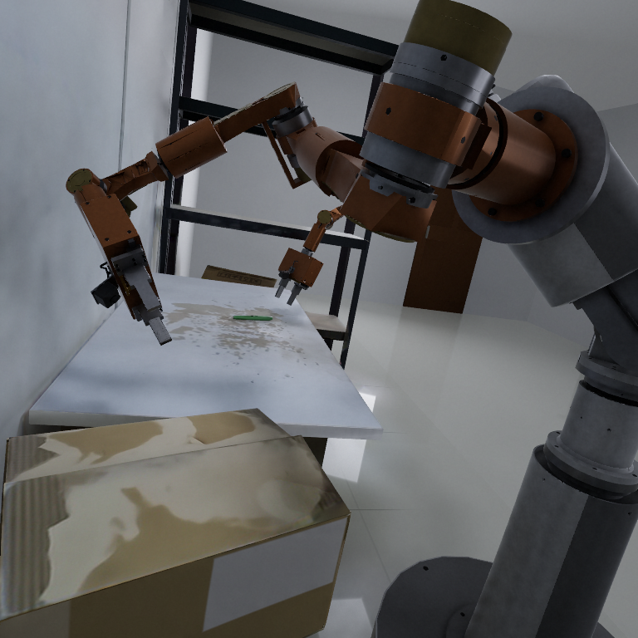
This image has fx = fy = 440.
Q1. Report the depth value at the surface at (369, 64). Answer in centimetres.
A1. approx. 206.0 centimetres

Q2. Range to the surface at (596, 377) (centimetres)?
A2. approx. 63.4 centimetres

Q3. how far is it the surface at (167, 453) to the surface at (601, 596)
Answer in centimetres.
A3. approx. 69.1 centimetres

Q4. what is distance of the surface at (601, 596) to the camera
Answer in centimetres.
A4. approx. 67.2 centimetres

